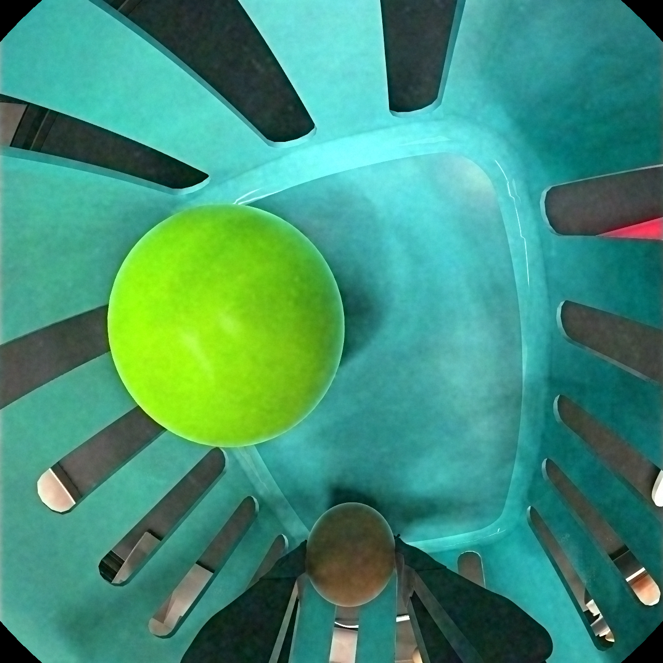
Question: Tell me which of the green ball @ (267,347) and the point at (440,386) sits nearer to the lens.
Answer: the green ball @ (267,347)

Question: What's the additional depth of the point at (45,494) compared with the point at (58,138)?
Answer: 7.6 centimetres

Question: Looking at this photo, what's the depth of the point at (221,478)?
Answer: 10.2 centimetres

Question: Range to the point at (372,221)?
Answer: 7.6 centimetres

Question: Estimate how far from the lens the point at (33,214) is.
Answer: 3.9 centimetres

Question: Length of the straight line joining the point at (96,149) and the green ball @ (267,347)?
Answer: 11.7 centimetres

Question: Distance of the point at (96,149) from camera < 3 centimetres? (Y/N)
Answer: N

